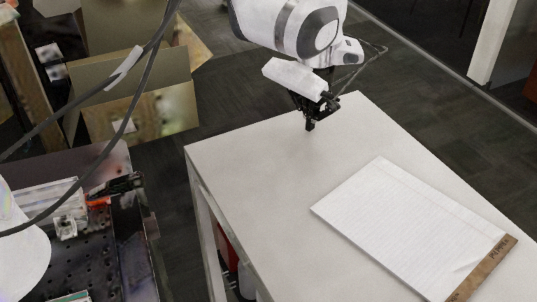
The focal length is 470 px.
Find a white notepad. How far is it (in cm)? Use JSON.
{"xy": [415, 225], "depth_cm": 84.4}
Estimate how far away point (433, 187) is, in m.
0.924
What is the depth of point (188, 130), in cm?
273.4
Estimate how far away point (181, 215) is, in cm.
224.9
